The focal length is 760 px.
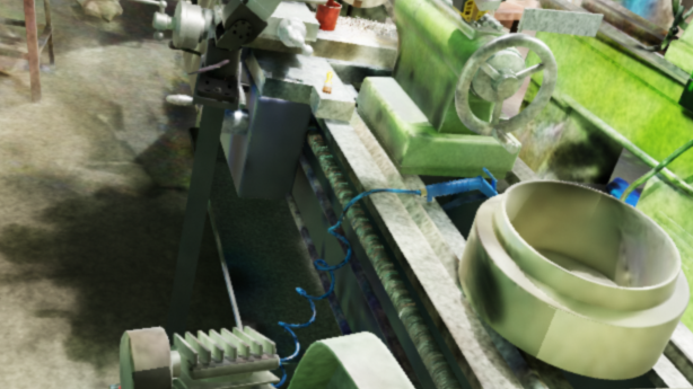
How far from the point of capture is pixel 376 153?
1.516m

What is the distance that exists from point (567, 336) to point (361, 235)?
0.490 metres

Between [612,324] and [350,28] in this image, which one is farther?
[350,28]

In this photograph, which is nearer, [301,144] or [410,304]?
[410,304]

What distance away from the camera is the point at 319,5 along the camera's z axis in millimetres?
1829

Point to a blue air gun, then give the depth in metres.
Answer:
(484, 188), 1.404 metres

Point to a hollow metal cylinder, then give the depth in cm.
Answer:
(612, 275), 123.3 cm

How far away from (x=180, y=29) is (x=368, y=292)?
31.96 inches

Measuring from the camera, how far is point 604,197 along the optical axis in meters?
1.232

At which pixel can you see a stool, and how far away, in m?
(33, 44), 2.939 m

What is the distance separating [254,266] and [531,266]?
1081 mm

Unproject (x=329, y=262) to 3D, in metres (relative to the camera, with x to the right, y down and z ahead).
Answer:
(-0.038, 0.148, 1.657)

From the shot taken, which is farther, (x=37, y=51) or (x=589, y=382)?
(x=37, y=51)

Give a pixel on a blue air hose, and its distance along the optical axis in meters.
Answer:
(378,191), 1.361 meters

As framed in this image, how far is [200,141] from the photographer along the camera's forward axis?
145.3cm

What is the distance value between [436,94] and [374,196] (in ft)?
0.934

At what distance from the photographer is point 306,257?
2.086 metres

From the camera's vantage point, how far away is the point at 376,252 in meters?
1.344

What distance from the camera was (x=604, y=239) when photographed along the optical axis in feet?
4.074

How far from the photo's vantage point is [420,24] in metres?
1.590

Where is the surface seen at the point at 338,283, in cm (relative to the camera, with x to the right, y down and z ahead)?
(-1.8, 18.8, 159.8)
